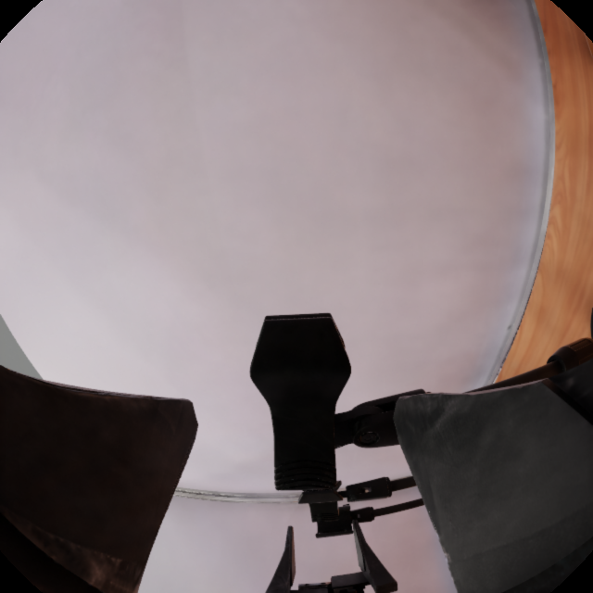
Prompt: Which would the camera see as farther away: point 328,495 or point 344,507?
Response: Point 344,507

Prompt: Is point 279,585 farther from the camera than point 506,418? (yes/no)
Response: Yes

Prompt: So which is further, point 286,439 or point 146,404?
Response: Point 286,439

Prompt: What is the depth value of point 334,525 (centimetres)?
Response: 25.1cm

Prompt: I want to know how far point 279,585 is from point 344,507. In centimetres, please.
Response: 12.4cm

